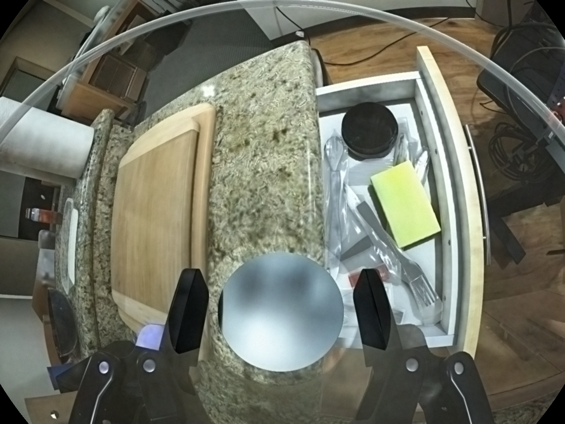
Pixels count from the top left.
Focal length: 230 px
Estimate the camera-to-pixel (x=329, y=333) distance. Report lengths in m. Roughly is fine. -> 0.10
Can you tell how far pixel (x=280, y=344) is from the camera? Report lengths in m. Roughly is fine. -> 0.10
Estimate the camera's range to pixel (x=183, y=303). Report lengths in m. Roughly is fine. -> 0.07
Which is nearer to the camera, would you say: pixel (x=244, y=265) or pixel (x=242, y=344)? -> pixel (x=242, y=344)
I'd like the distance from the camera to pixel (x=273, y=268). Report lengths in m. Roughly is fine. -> 0.12
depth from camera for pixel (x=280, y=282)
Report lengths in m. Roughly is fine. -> 0.12
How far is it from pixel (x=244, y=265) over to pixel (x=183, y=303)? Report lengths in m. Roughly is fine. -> 0.05
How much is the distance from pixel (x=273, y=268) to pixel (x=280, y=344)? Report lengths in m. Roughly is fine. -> 0.04
